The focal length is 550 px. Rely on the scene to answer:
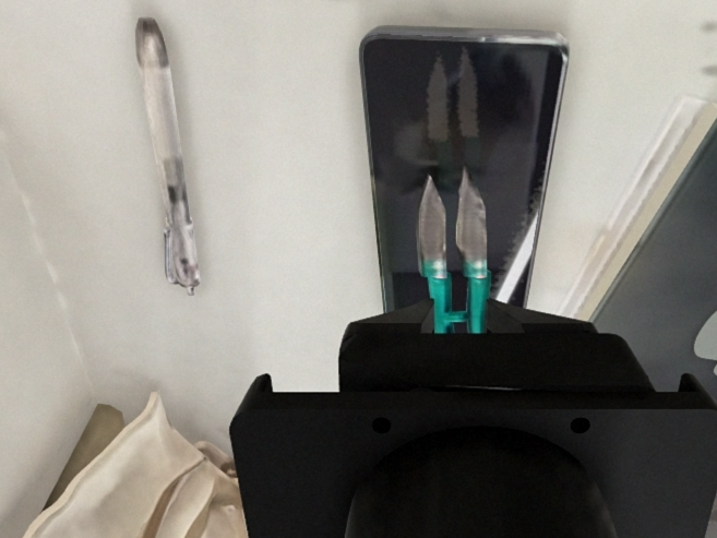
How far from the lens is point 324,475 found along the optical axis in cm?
11.8

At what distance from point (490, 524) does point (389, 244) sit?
0.581ft

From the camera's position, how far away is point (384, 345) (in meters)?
0.132

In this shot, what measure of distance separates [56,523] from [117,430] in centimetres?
8.7

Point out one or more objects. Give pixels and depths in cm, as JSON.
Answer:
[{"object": "clear pen", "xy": [179, 248], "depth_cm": 27.9}, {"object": "teal thread snips", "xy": [467, 192], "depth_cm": 17.0}]

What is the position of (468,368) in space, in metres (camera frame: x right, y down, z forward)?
(0.026, 0.023, 0.124)

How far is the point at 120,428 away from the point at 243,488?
32.8 centimetres

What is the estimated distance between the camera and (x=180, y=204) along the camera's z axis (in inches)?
10.31

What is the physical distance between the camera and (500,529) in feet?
0.282

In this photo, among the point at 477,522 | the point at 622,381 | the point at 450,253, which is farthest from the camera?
the point at 450,253

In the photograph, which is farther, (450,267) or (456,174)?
(450,267)

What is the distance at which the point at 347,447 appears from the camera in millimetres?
115

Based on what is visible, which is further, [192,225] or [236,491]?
[236,491]

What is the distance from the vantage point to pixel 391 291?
0.278m

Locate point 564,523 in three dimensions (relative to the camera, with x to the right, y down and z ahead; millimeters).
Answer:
(35, 43, 89)

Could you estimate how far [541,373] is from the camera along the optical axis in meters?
0.117

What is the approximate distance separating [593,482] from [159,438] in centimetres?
31.7

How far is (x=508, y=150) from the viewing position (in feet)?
0.697
